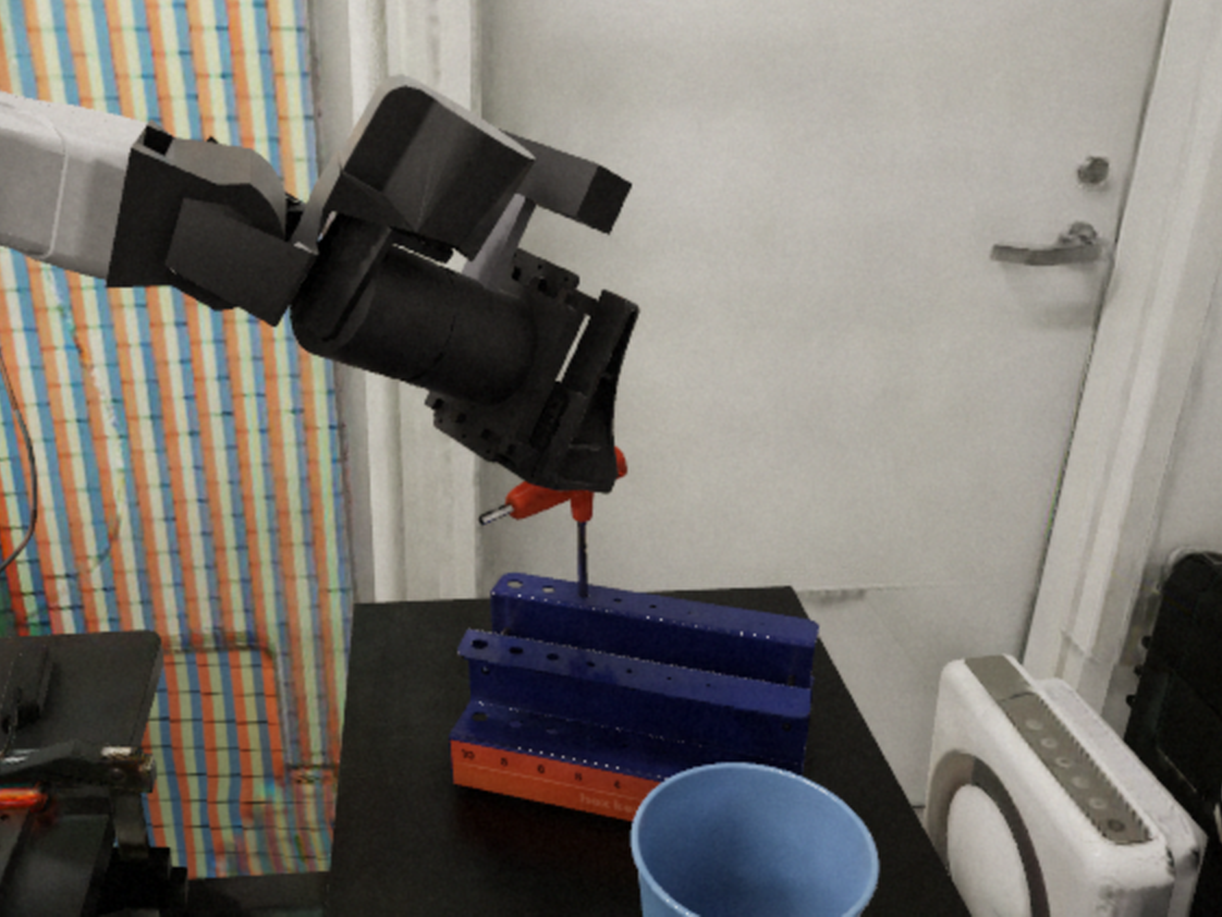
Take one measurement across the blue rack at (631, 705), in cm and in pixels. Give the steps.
True size: about 18.9 cm
Edges: (471, 680), (808, 734)
Size in the image = sqrt((808 - 471)^2 + (734 - 680)^2) = 341 px
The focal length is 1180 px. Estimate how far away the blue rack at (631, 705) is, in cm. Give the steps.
Depth = focal length * true size / size in the image = 1180 * 18.9 / 341 = 65.4 cm
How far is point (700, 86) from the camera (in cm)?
149.3
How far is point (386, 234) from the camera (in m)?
0.484
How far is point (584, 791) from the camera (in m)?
0.639
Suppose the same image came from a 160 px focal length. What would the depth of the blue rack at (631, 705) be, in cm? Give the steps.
Depth = focal length * true size / size in the image = 160 * 18.9 / 341 = 8.9 cm
